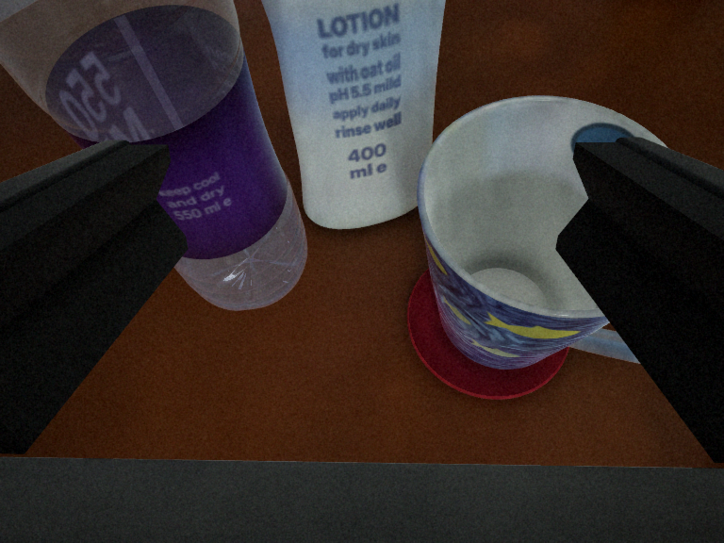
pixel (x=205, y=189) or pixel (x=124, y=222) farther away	pixel (x=205, y=189)
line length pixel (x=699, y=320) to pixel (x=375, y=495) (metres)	0.055
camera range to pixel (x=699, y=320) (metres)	0.060
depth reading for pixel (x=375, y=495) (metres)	0.024
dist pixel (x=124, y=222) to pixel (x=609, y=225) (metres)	0.083
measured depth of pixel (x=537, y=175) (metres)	0.228
